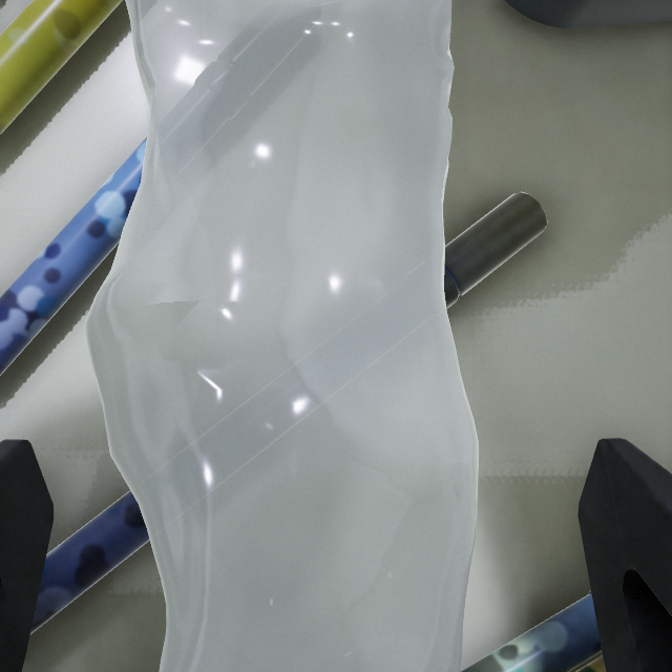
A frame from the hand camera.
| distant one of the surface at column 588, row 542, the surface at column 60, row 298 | the surface at column 60, row 298 |
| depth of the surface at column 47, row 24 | 11.9 cm |
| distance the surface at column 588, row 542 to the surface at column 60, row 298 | 8.5 cm |
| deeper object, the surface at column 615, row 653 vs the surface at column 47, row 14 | the surface at column 47, row 14 |
